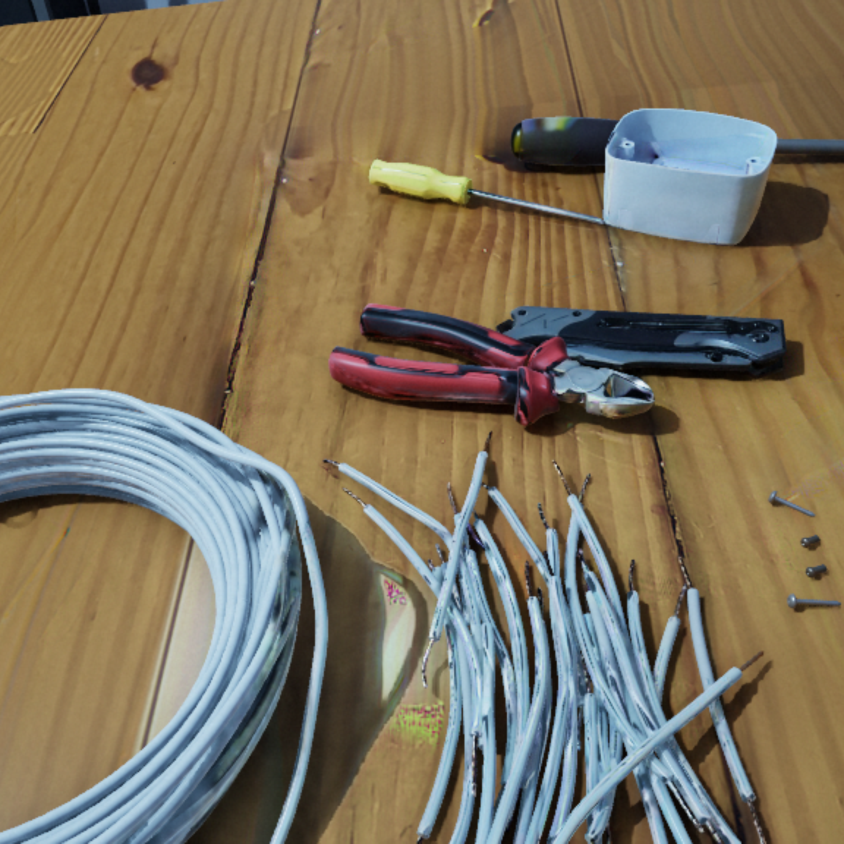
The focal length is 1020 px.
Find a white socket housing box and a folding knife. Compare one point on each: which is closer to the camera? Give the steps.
White socket housing box: at (676, 153), depth ~ 60.9 cm
Folding knife: at (632, 349), depth ~ 49.6 cm
Compare the depths: 49.6 < 60.9
Closer: folding knife
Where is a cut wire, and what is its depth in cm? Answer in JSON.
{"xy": [699, 701], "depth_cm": 35.1}
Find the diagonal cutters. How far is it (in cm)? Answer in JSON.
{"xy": [550, 381], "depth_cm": 47.6}
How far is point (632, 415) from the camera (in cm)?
46.1
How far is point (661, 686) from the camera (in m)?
0.366
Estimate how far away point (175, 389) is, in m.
0.538
